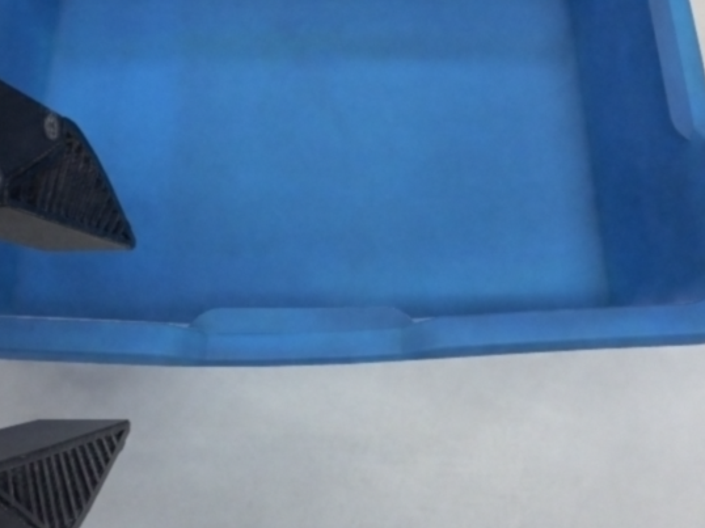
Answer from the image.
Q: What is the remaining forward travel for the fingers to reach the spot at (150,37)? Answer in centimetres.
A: about 13.8 centimetres
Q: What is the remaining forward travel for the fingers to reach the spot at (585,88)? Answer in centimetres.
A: about 15.0 centimetres
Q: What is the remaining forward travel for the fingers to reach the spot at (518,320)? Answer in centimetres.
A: about 4.6 centimetres
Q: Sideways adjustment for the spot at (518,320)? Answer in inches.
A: right by 4.8 inches
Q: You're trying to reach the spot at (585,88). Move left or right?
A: right
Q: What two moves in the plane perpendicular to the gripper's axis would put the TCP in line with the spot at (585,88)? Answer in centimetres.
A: right by 17.4 centimetres, then up by 12.1 centimetres
